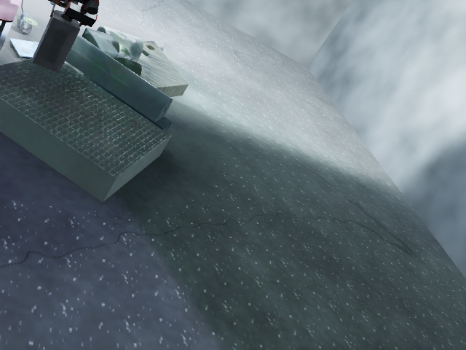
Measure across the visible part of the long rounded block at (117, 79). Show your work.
Actual span: about 18.1 cm
Edge pixels: (110, 91), (126, 67)
Span in the image = sqrt((126 - 110)^2 + (91 - 67)^2) = 29 px
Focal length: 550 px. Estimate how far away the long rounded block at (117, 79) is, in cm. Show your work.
Depth = focal length * actual span / span in the image = 550 * 18.1 / 29 = 343.3 cm
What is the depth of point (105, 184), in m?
2.665
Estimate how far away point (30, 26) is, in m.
3.741
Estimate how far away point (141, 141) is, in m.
3.097
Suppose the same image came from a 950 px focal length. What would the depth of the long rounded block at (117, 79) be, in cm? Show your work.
Depth = focal length * actual span / span in the image = 950 * 18.1 / 29 = 592.9 cm
